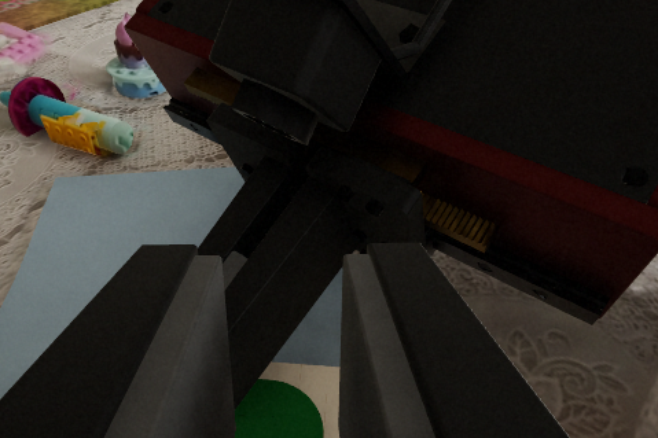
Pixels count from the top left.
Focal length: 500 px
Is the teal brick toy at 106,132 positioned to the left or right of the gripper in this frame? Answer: Hmm, left.
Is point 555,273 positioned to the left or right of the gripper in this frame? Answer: Hmm, right.
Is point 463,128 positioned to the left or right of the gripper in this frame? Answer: Hmm, right.
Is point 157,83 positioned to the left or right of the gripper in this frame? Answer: Hmm, left.
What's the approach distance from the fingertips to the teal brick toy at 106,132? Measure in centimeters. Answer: 19 centimeters from the fingertips.
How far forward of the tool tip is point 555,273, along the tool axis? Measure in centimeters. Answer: Something like 5 centimeters.
